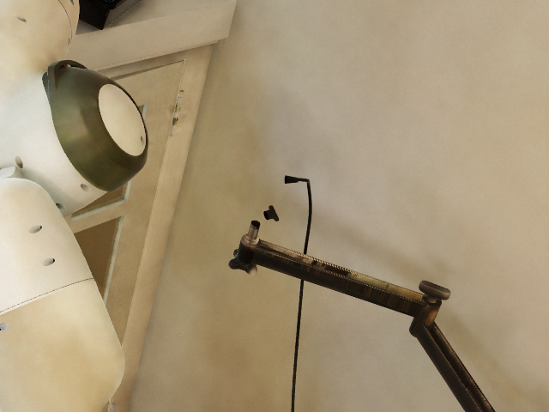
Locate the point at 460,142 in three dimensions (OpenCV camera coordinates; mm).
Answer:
(224, -77, 1653)

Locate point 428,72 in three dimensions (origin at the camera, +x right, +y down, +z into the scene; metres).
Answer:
(0.187, -0.162, 1.663)

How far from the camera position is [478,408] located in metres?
1.55

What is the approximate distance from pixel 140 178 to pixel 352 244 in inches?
14.98

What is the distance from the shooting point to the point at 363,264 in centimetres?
185.5

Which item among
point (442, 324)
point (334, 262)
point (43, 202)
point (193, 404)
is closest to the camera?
point (43, 202)

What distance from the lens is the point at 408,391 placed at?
1.85 metres

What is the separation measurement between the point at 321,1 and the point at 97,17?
29.0 centimetres

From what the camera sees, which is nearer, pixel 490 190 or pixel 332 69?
pixel 490 190

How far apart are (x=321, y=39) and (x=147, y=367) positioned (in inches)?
31.54

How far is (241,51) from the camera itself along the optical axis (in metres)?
1.93

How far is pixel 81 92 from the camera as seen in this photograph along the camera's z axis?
46.28 inches

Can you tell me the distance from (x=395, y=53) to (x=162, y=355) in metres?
0.83

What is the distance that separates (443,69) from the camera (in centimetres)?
164.2

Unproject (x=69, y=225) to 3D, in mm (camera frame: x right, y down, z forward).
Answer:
(-301, 28, 2013)

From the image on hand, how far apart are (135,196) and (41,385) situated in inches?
39.24

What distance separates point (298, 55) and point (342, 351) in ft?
1.40

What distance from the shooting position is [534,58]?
60.27 inches

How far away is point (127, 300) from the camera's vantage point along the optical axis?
7.361ft

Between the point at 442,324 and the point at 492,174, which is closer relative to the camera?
the point at 492,174

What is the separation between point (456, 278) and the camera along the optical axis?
5.648 ft

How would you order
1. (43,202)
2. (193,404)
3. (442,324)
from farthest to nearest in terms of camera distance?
(193,404) → (442,324) → (43,202)

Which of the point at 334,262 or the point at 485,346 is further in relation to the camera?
the point at 334,262
